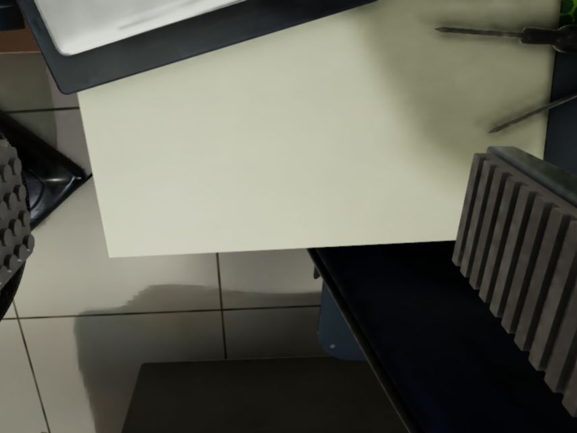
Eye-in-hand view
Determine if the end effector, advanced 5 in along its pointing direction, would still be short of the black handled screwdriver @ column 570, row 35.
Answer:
Yes
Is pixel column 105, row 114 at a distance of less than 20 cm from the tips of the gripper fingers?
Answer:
No
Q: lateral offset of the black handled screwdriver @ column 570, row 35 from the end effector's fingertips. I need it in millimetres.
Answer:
Right: 229 mm
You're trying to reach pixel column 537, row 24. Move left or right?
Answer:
Right
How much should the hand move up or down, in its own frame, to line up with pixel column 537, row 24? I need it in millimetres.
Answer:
Up: 17 mm
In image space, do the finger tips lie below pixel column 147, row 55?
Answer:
Yes
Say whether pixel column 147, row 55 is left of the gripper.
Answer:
Yes
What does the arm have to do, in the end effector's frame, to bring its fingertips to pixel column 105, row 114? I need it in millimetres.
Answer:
Left: 115 mm, down: 52 mm, forward: 302 mm
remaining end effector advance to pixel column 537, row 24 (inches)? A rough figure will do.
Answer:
12 in
